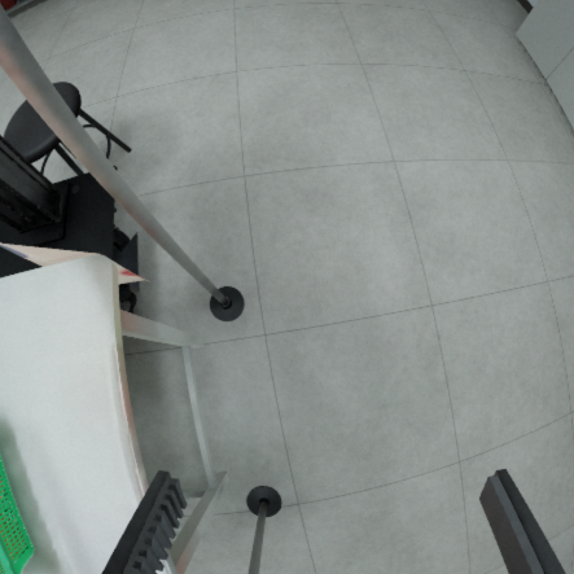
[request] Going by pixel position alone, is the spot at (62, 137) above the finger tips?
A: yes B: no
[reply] A
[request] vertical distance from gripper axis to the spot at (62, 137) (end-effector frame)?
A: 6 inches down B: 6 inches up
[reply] B
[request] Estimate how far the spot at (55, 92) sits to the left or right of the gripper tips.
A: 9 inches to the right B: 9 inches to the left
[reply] B
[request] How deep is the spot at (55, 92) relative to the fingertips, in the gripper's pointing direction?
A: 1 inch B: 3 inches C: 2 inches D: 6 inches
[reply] D
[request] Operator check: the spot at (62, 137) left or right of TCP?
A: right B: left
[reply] B
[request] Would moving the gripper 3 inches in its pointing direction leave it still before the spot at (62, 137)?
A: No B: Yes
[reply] B
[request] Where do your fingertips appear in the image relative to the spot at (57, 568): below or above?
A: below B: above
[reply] B
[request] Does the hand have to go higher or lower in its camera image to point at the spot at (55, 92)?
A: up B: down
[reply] A
